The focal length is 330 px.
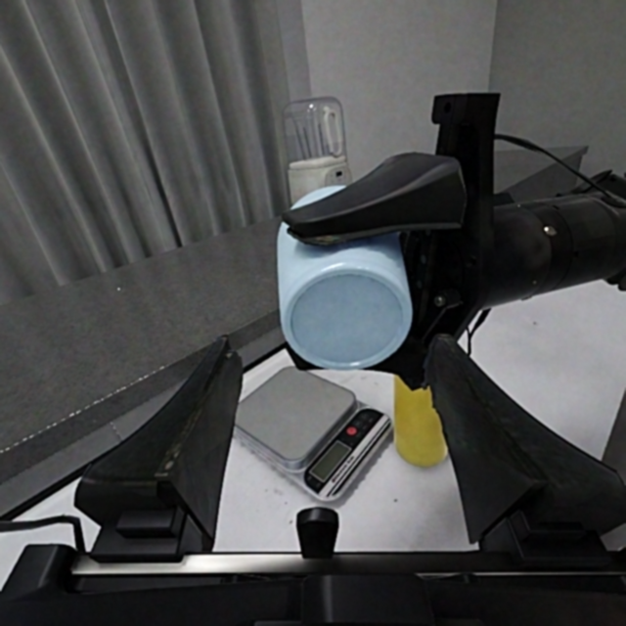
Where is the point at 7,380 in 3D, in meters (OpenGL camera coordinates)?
(-0.471, -0.105, -0.507)

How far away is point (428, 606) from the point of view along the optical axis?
5.1 cm

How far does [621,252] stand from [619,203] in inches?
1.17

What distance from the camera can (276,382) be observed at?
1.668 ft

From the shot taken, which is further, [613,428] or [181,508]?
[613,428]

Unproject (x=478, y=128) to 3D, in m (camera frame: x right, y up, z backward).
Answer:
(0.069, 0.077, -0.138)

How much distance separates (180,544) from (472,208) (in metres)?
0.164

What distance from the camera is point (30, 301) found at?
31.80 inches

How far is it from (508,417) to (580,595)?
0.040 m

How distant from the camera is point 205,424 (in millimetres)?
102

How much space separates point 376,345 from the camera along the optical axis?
147mm

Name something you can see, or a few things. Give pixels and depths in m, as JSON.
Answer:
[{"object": "silver electronic scale", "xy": [275, 414], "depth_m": 0.452}]

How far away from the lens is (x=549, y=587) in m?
0.080

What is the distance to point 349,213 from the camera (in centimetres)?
13.1

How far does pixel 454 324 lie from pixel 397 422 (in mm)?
244

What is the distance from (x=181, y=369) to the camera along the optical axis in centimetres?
50.4

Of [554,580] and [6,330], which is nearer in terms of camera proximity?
[554,580]

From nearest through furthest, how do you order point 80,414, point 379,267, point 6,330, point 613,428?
point 379,267
point 80,414
point 6,330
point 613,428
